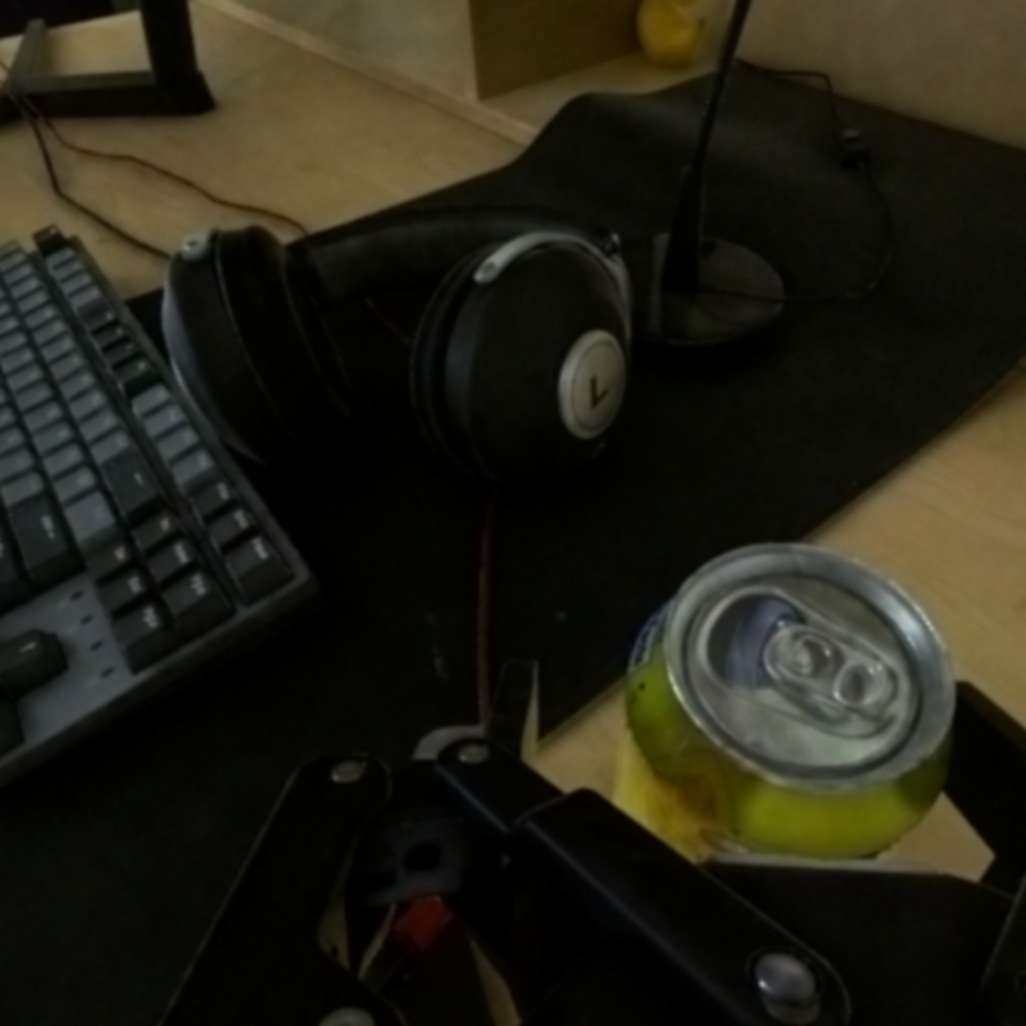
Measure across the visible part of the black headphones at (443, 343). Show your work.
Physical size ≈ 18.2 cm
Edges: (163, 328), (628, 353)
Size in pixels = sqrt((628 - 163)^2 + (353 - 328)^2) = 466 px
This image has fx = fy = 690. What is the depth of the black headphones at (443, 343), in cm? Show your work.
Distance from the camera = focal length * physical size / size in pixels = 690 * 18.2 / 466 = 26.9 cm
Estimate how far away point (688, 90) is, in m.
0.608
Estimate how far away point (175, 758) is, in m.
0.247
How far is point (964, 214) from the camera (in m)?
0.455
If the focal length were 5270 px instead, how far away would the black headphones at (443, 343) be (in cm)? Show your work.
Distance from the camera = focal length * physical size / size in pixels = 5270 * 18.2 / 466 = 205.8 cm
